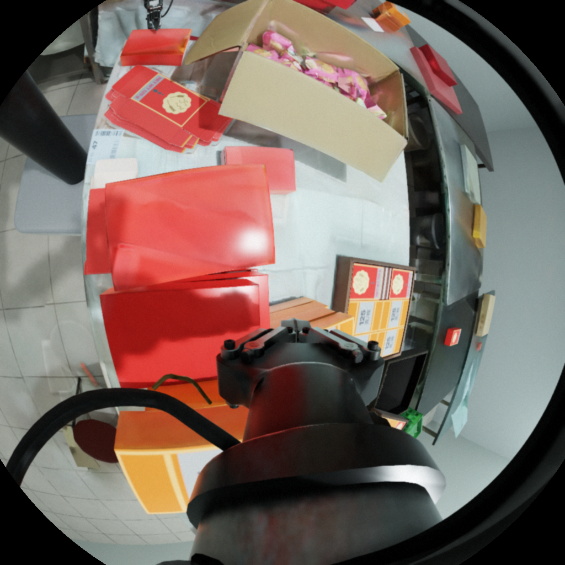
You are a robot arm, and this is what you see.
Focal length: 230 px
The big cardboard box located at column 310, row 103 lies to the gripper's right.
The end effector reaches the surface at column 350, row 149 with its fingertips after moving 13.1 centimeters right, 29.1 centimeters up and 22.4 centimeters forward.
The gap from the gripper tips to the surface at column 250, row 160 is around 34.5 centimeters.
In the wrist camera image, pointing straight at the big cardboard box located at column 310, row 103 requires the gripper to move up.
